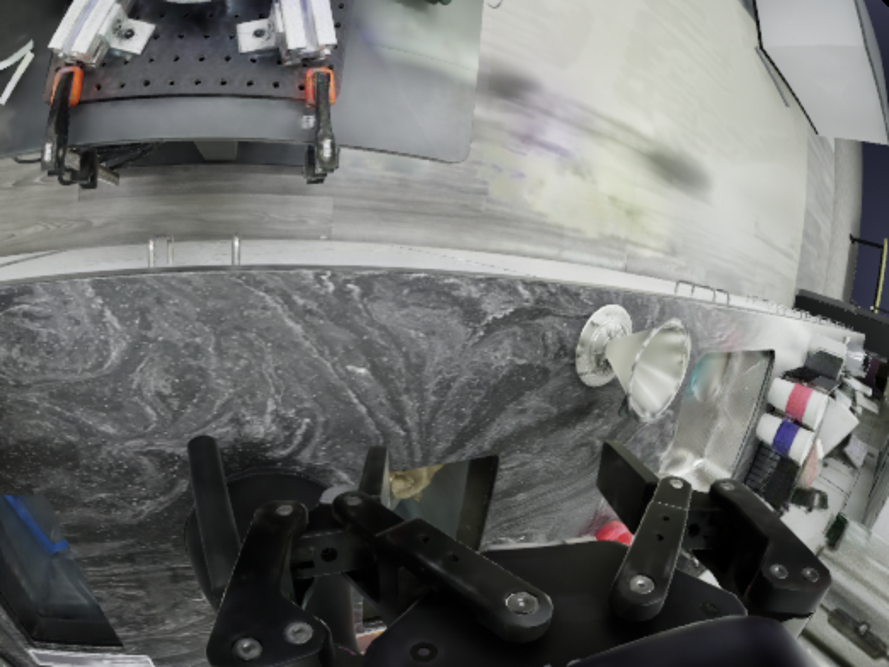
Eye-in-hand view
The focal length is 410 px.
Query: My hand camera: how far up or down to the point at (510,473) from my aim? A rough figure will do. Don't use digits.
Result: Down fourteen centimetres.
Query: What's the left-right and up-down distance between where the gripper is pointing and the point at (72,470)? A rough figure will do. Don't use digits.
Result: Left thirty-one centimetres, down seven centimetres.
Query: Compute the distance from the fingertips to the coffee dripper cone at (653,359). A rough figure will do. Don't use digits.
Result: Thirty-three centimetres.
